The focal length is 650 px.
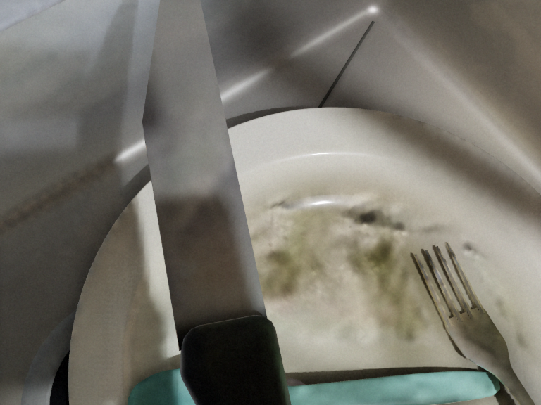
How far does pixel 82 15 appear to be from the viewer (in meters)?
0.275

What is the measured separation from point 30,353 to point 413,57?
11.50 inches

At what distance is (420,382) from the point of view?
324 mm

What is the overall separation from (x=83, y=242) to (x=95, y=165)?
0.046 metres

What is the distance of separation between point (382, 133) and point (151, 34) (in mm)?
138

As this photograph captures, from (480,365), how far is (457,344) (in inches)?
0.62

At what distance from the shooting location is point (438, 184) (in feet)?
1.186

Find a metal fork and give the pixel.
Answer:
[485,336]

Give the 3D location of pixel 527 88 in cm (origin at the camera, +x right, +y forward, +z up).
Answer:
(14.7, 37.1, 6.5)

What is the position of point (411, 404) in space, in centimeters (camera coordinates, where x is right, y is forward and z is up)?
(6.9, 31.9, -9.9)

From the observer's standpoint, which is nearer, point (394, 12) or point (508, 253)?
point (508, 253)

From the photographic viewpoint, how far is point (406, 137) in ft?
1.201

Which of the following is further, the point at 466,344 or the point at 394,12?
the point at 394,12

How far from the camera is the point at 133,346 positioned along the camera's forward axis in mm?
312

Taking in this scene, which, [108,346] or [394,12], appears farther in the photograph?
[394,12]

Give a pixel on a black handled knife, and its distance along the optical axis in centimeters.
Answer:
(188, 185), 17.5 centimeters

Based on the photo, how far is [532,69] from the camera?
360mm

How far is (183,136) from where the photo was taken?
18.0 centimetres

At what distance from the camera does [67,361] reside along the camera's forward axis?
0.331 m
